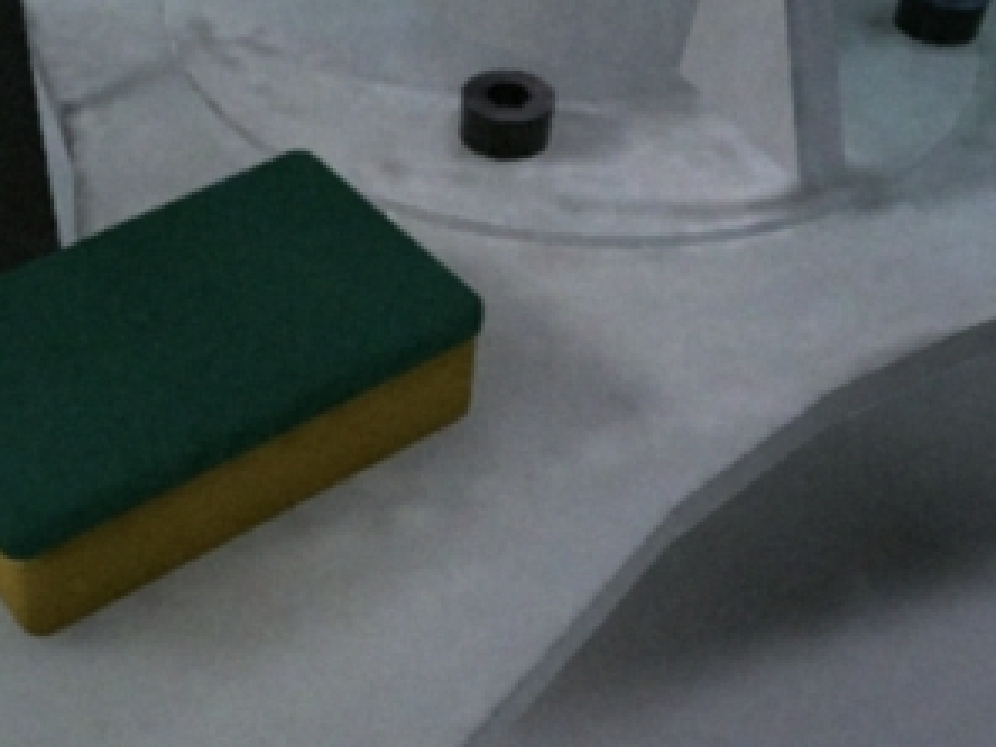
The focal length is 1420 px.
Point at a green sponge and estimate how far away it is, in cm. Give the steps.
Position in the image: (274, 291)
Edges: (112, 225), (268, 521)
Span in the image = √((268 - 112)² + (521 - 225)²) = 335 px
Real span ≈ 6.9 cm
Distance from the camera = focal length · real span / span in the image = 1420 · 6.9 / 335 = 29.2 cm
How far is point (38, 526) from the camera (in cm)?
23.4
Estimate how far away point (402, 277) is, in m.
0.281
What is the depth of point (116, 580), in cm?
25.5
